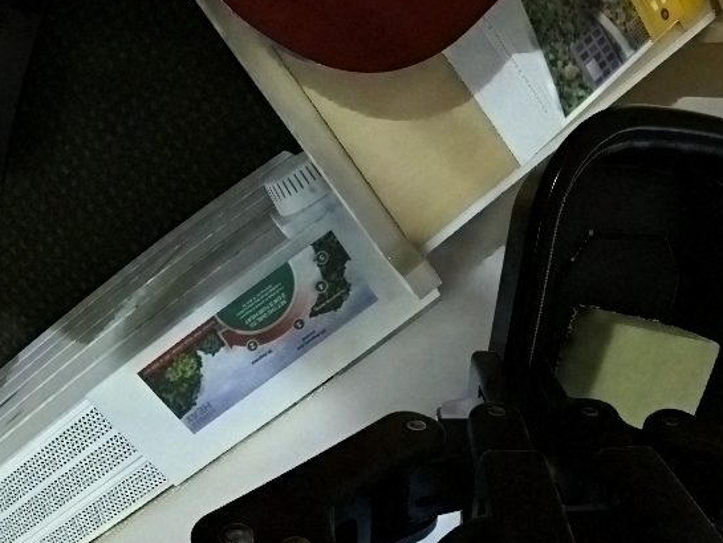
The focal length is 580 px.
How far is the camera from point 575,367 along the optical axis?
0.188 meters

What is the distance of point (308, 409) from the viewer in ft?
1.609

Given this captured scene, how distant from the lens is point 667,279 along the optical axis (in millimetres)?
206

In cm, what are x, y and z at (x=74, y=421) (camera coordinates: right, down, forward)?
(-25.0, 13.0, 44.7)

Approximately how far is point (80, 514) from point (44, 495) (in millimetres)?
39

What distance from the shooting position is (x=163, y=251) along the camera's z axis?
75.1 centimetres

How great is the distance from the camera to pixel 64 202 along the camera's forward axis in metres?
0.950

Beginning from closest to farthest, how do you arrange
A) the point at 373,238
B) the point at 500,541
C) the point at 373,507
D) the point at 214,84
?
the point at 500,541
the point at 373,507
the point at 373,238
the point at 214,84

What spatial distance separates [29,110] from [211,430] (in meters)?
0.745

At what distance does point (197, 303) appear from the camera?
47.1 centimetres

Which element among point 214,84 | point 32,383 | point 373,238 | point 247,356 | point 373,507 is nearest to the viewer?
point 373,507

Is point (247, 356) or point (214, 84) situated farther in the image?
point (214, 84)

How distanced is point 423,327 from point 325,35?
0.283 metres

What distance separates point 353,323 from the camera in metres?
0.497

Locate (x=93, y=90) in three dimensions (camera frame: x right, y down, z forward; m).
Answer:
(-0.479, -0.315, 0.913)

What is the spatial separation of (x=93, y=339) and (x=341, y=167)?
15.23 inches

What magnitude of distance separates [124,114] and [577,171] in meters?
0.969

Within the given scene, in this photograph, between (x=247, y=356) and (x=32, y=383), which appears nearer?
(x=247, y=356)

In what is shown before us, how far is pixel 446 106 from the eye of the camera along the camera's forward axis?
0.376 m

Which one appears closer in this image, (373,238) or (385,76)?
(385,76)

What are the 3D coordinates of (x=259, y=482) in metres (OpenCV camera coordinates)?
(-0.084, 0.170, 0.439)

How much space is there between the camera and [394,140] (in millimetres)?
372

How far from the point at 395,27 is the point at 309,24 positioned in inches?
1.84
